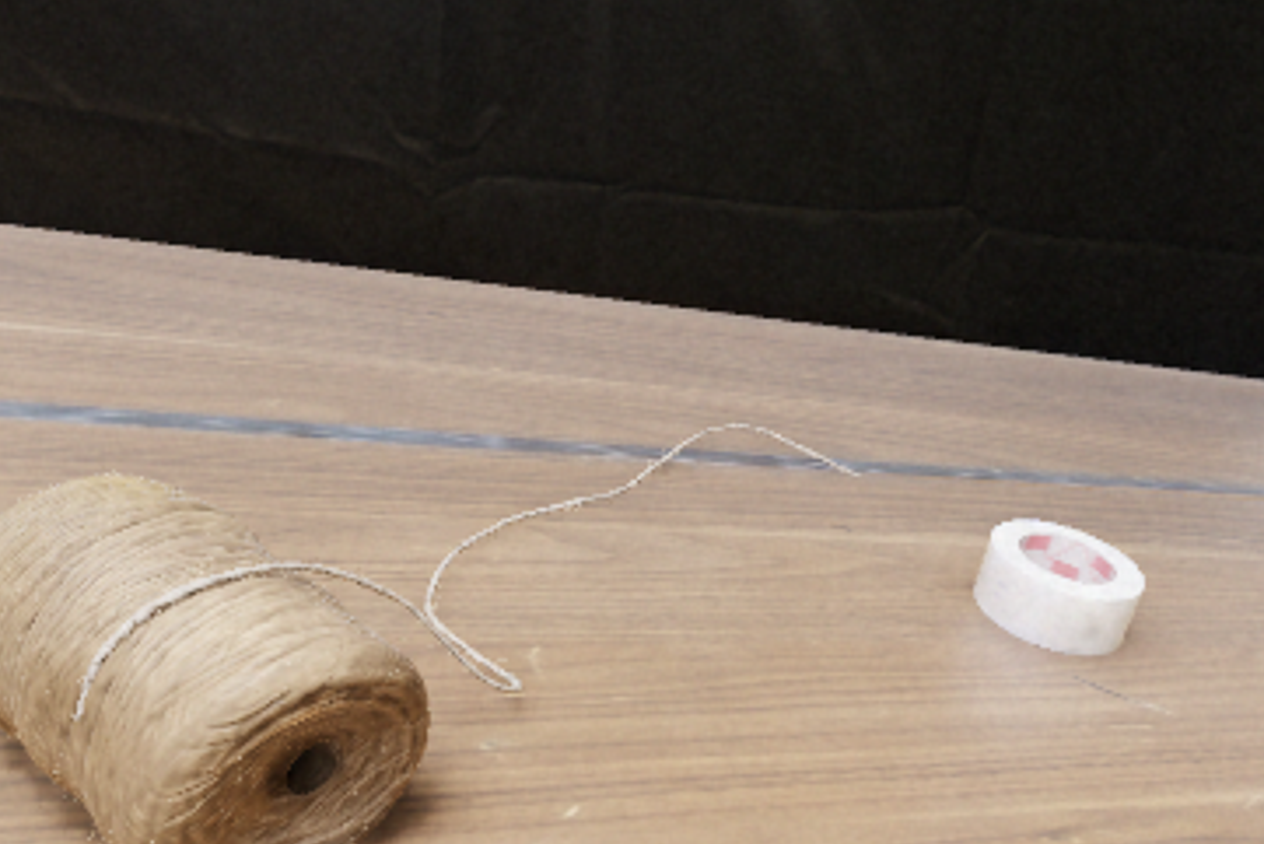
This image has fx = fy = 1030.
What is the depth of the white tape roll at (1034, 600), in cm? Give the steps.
Actual size ≈ 6.4 cm
Opposite edges: (982, 564), (1133, 614)
Size in the image = √((1133 − 982)² + (614 − 564)²) = 159 px
Depth = focal length × actual size ÷ size in the image = 1030 × 6.4 ÷ 159 = 41.5 cm
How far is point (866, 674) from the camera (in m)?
0.382
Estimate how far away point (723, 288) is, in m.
0.774
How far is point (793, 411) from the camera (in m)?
0.618
